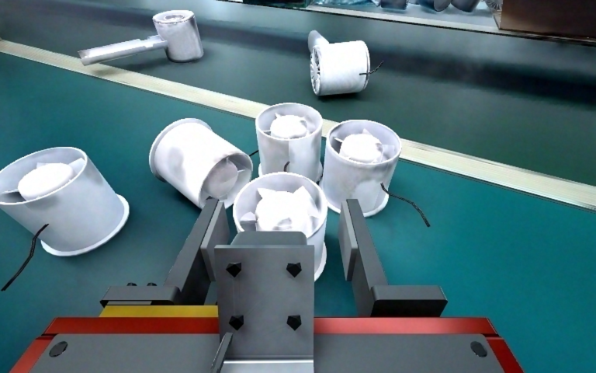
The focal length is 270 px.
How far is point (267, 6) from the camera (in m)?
0.64
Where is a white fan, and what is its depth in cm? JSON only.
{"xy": [178, 47], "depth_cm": 38.6}
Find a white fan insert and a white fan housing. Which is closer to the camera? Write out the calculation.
White fan insert: pixel (207, 170), depth ≈ 16.9 cm
White fan housing: pixel (342, 67), depth ≈ 29.5 cm
Comparison: 16.9 < 29.5
Answer: white fan insert
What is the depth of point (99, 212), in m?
0.18
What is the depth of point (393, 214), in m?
0.20
